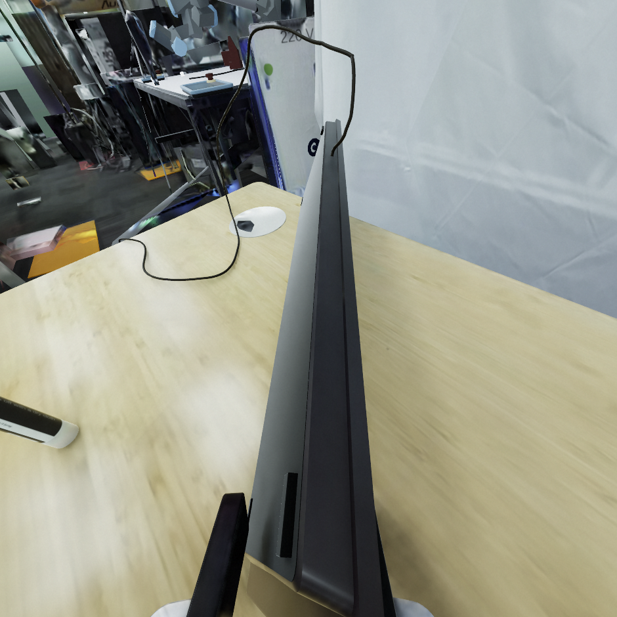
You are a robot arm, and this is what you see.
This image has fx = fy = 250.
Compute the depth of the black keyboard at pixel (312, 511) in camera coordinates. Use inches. ~2.6 inches.
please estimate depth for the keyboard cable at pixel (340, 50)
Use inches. ~7.8 inches.
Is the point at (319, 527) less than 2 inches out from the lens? No.
